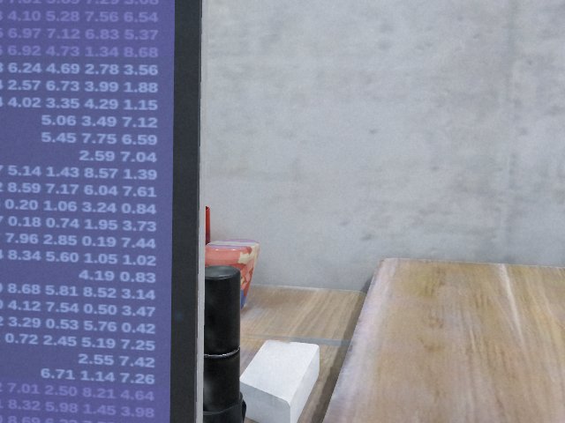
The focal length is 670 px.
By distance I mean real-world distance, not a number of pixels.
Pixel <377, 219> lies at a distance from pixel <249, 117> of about 0.253 m.
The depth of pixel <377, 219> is 1.026 m.
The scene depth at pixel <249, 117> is 1.045 m.
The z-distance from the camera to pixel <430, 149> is 0.990 m.
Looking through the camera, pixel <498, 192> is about 0.978 m away.
